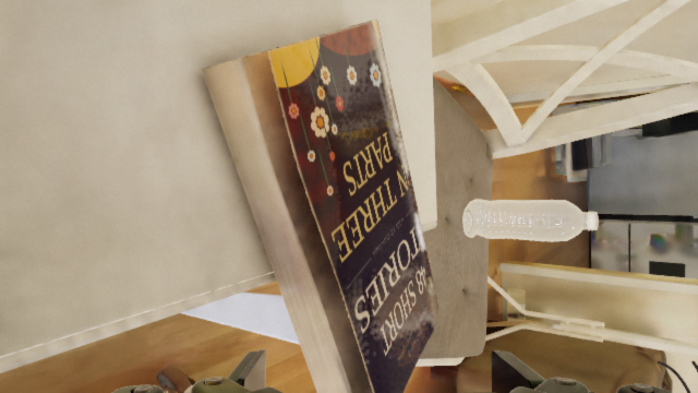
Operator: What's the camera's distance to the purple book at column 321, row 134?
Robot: roughly 19.2cm
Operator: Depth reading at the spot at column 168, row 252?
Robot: roughly 18.0cm
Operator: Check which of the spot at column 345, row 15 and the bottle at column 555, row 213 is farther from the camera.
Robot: the bottle at column 555, row 213
